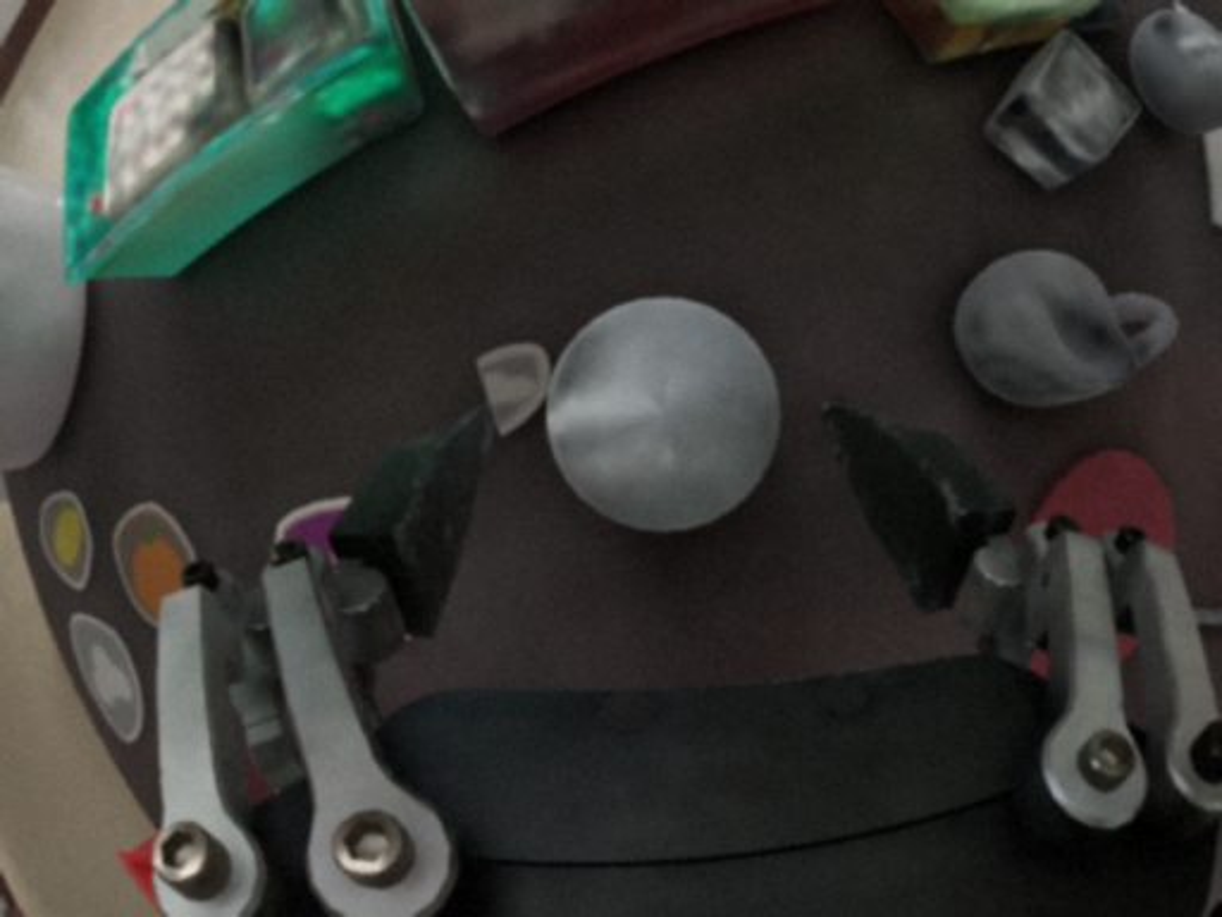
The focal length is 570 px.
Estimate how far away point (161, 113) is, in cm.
12.7
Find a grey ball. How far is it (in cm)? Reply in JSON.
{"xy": [655, 378], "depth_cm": 11.0}
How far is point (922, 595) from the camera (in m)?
0.082
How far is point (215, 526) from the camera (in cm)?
18.4
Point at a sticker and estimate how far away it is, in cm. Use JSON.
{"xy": [68, 521], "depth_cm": 19.4}
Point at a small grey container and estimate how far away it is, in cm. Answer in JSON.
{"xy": [1034, 309], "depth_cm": 11.4}
